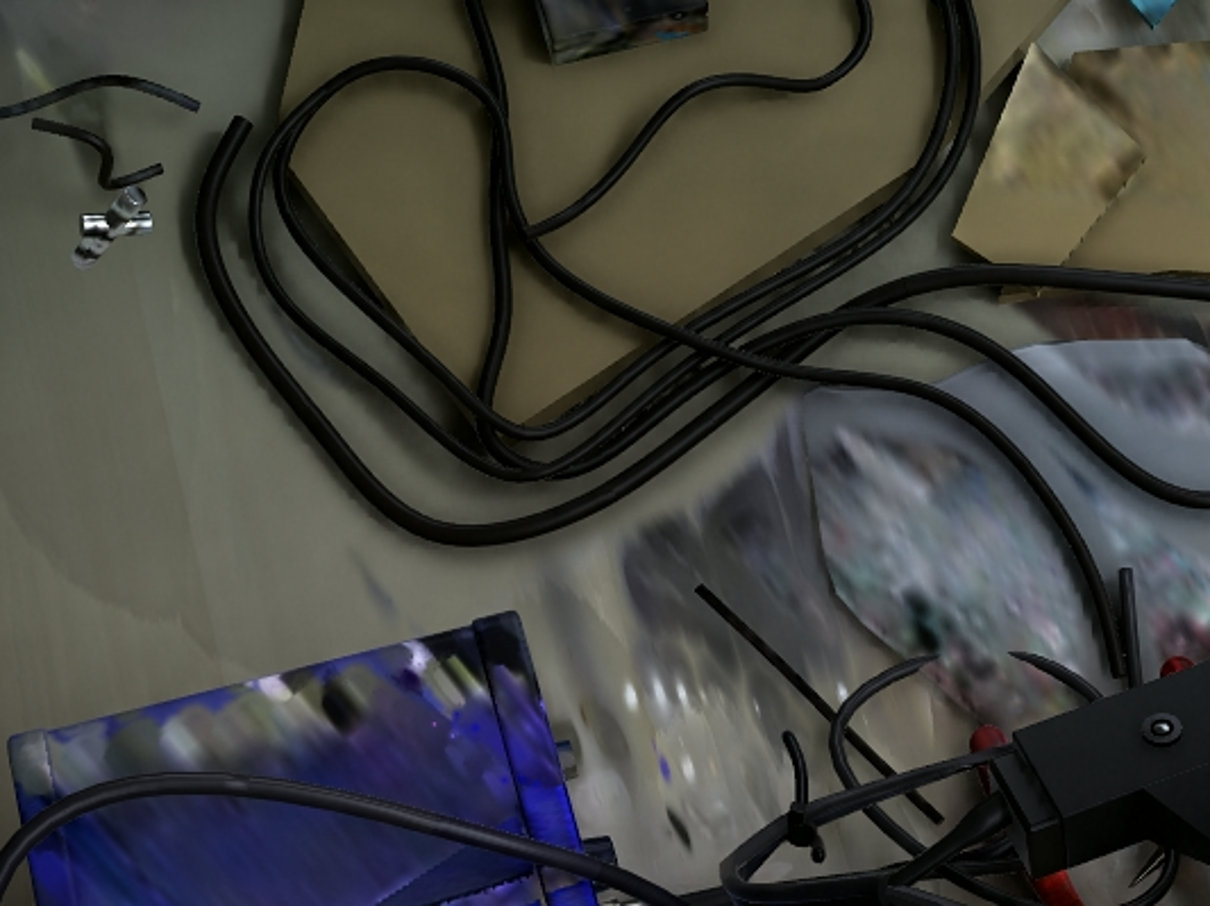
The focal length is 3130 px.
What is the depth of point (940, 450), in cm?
109.0
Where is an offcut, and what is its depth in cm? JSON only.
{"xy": [1040, 207], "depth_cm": 113.2}
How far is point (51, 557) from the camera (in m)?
1.079
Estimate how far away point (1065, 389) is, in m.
1.101
